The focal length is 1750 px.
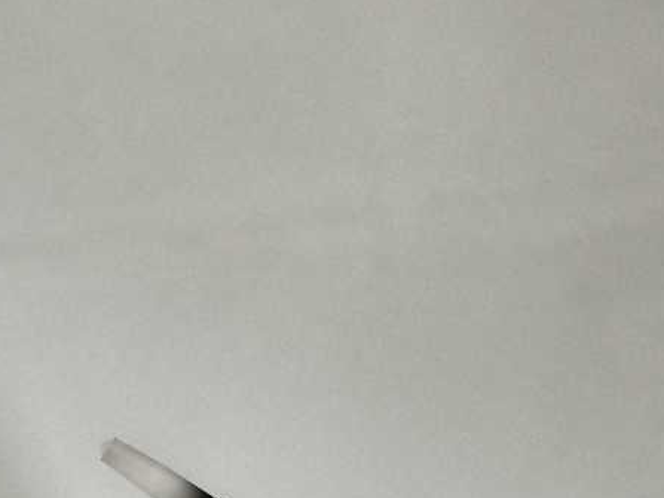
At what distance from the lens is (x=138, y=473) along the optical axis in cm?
10.0

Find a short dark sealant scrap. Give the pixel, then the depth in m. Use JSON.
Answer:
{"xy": [135, 466], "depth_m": 0.100}

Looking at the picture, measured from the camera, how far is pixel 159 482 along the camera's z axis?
9.9 cm

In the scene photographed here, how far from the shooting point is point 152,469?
99 millimetres

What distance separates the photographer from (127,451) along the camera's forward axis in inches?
3.92

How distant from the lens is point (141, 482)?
3.93 inches

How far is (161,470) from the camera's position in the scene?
0.099 m

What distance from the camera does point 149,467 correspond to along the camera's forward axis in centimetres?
9.9

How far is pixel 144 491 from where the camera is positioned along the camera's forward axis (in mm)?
100
